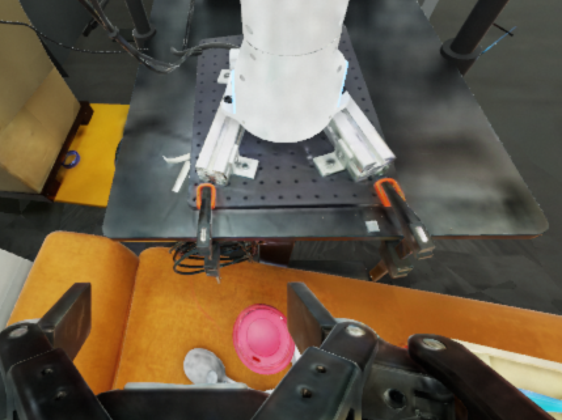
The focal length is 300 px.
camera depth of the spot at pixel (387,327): 0.729 m
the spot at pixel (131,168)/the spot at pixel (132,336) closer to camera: the spot at pixel (131,168)
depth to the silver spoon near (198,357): 0.649 m
